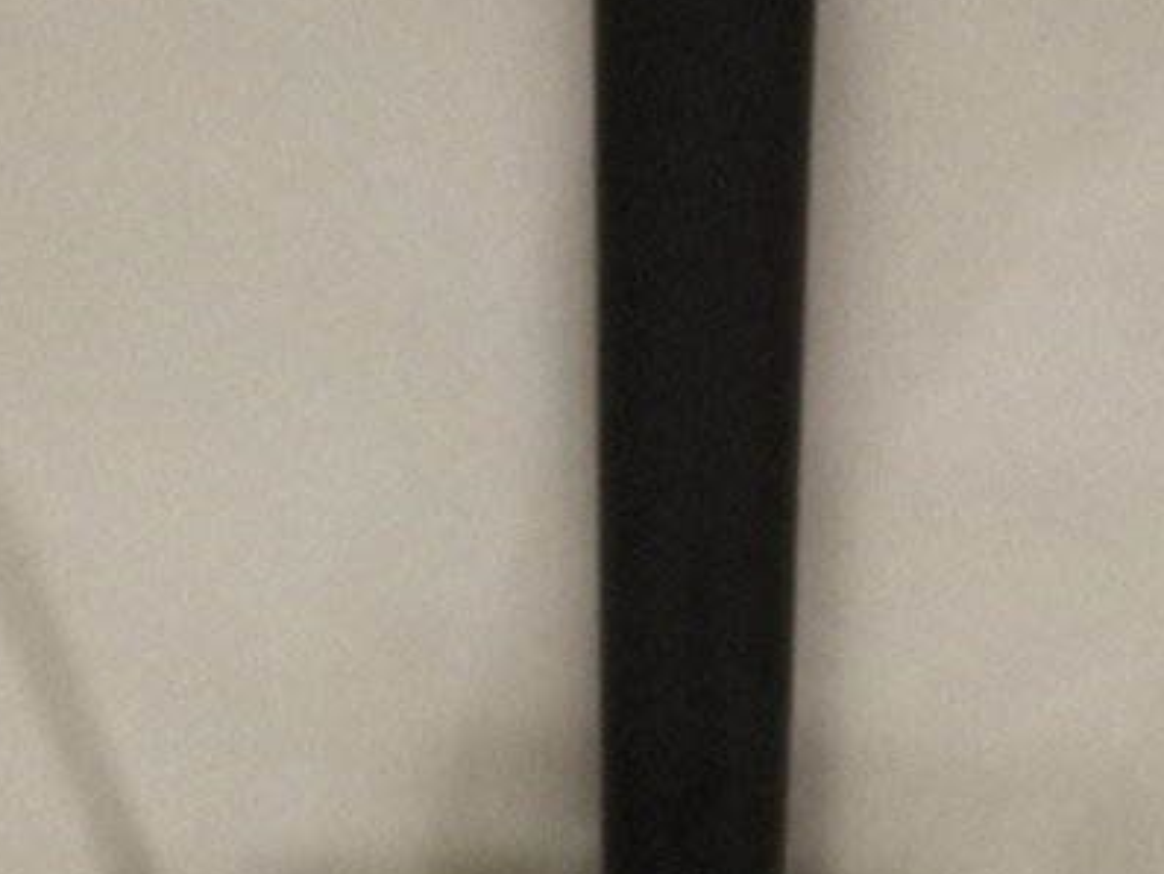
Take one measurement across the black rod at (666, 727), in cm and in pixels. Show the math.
Real size ≈ 1.0 cm
Endpoints: (598, 727), (790, 727)
Size in the image = 790 - 598 = 192 px
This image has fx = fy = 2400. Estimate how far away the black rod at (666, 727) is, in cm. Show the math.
Depth = focal length · real size / size in the image = 2400 · 1.0 / 192 = 12.5 cm
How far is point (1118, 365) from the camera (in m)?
0.13
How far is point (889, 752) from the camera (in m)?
0.14
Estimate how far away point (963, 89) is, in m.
0.12
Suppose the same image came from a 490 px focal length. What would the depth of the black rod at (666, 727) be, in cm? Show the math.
Depth = focal length · real size / size in the image = 490 · 1.0 / 192 = 2.6 cm
